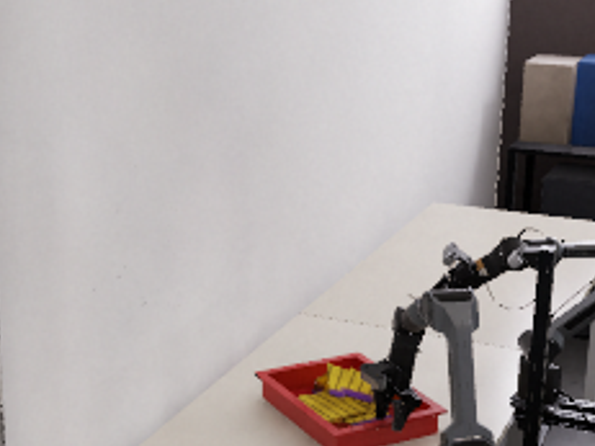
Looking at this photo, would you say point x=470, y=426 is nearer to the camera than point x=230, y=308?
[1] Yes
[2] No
1
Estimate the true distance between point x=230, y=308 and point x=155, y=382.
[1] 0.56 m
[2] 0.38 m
2
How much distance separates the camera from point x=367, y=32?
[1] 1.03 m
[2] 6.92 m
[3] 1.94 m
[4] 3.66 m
4
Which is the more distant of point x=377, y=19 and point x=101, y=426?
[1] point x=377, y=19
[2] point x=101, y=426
1
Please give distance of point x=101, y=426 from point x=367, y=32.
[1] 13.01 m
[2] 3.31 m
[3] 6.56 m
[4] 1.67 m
4
